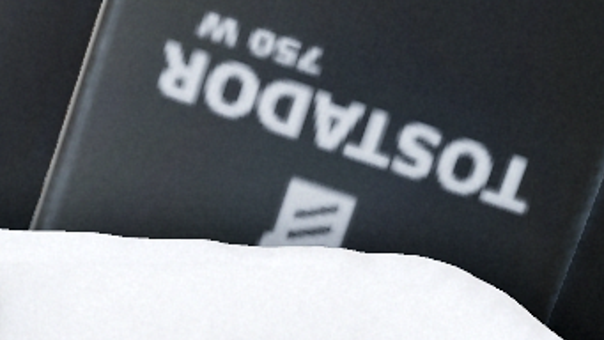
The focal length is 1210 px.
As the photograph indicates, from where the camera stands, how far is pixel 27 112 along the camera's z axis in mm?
141

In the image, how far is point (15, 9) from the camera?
0.454ft

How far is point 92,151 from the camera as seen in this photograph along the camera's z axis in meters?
0.141

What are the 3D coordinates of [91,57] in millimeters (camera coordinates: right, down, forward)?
(-25, -13, 139)

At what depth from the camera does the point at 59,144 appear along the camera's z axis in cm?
14.1

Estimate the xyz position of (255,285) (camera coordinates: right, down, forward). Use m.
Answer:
(-0.005, 0.012, 0.122)

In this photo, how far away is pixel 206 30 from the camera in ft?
0.456

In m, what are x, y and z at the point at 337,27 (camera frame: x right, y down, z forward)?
(0.004, -0.016, 0.139)

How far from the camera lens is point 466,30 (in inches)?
5.53

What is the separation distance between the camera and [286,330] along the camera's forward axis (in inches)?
4.83

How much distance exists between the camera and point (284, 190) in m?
0.142

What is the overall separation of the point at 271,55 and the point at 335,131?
0.012 meters

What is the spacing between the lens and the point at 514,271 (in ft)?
0.478
